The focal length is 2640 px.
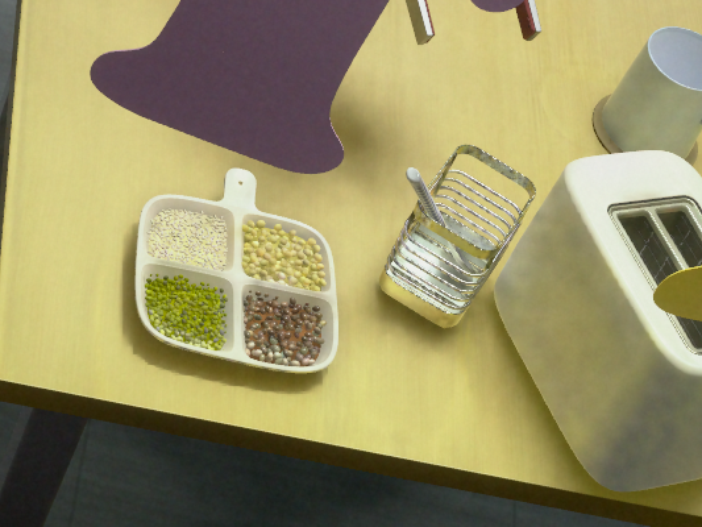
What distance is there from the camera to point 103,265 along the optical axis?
203.6cm

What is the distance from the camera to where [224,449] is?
2.941 meters

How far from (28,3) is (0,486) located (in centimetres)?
40.4

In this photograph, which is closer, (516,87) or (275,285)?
(275,285)

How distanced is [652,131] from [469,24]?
19.9 centimetres

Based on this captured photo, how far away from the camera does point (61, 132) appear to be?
2.114 metres

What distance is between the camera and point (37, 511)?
6.987 ft

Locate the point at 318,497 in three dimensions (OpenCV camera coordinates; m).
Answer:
(-0.037, 0.260, 2.941)

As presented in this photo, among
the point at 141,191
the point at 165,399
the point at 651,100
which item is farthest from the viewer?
the point at 651,100

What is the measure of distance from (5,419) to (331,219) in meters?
0.830

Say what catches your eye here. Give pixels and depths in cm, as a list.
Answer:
- silver wire utensil holder (420, 257): 206.5 cm
- white divided tray (235, 203): 209.2 cm
- white cup (649, 103): 227.8 cm

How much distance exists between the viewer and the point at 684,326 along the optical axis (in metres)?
2.017

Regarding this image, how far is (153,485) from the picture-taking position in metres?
2.877

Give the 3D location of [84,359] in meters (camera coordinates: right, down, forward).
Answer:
(-0.198, 0.071, 1.969)

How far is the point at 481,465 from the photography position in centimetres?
202.9

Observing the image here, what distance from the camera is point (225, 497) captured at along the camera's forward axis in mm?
2898

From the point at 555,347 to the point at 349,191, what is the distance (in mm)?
236

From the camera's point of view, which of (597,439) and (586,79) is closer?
(597,439)
